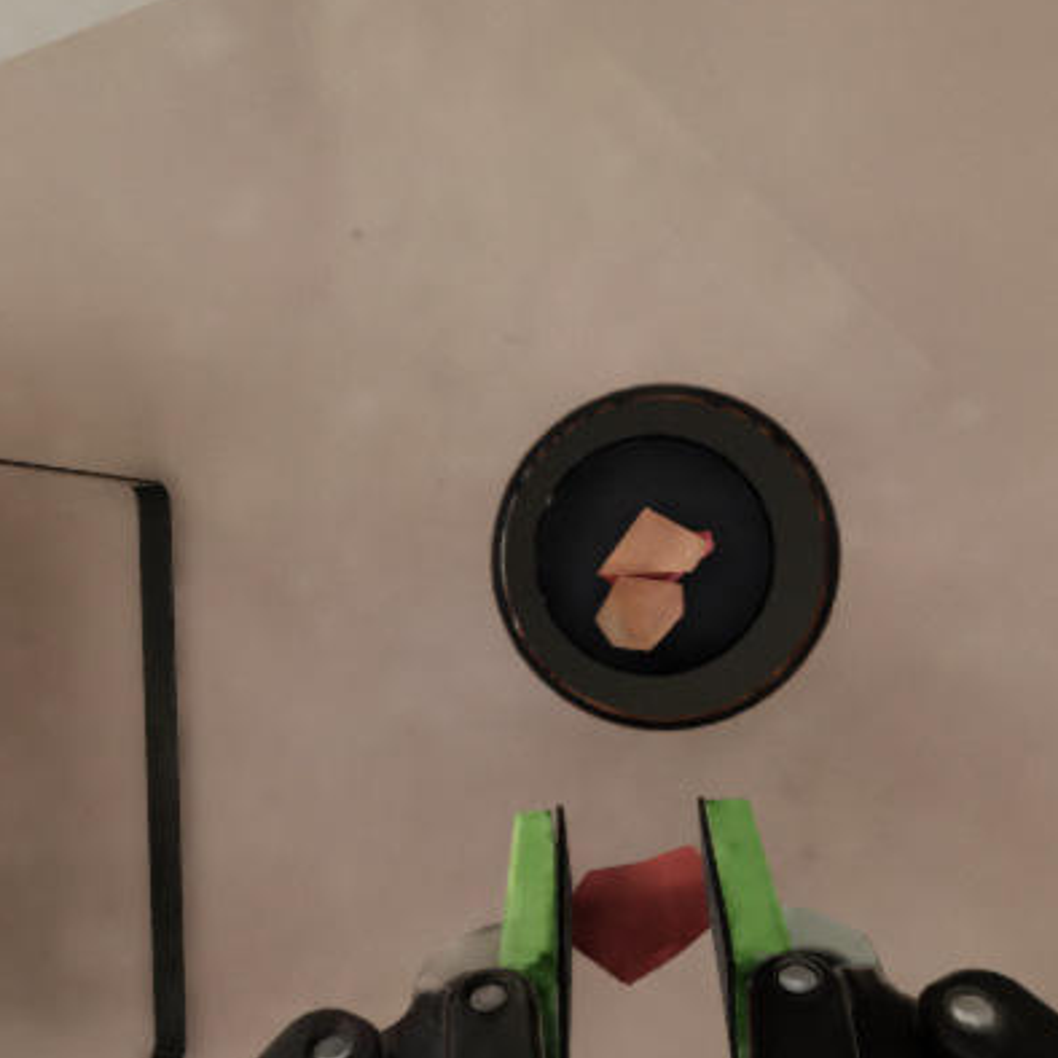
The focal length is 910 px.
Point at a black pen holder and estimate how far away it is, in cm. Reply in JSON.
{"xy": [672, 463], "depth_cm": 29.9}
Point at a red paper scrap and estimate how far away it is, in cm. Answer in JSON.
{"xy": [632, 914], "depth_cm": 15.7}
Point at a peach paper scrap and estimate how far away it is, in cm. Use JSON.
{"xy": [661, 535], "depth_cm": 29.4}
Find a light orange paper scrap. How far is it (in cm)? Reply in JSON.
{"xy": [643, 605], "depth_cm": 29.3}
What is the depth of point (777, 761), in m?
0.305
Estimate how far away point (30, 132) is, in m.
0.313
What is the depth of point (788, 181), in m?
0.293
